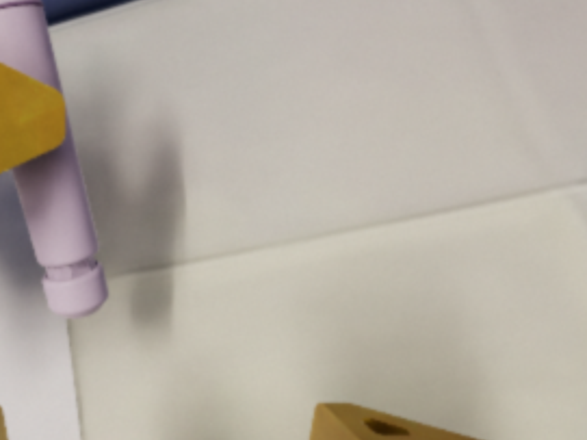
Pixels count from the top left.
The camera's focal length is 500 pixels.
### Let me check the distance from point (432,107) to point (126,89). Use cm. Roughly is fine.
16 cm

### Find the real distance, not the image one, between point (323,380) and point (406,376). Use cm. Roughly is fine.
3 cm

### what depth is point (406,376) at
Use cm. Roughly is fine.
22 cm

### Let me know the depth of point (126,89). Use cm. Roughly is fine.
29 cm

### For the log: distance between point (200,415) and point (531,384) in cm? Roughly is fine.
13 cm

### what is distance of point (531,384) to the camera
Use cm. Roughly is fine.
23 cm

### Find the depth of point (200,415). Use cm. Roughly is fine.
21 cm

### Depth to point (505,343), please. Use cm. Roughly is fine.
23 cm

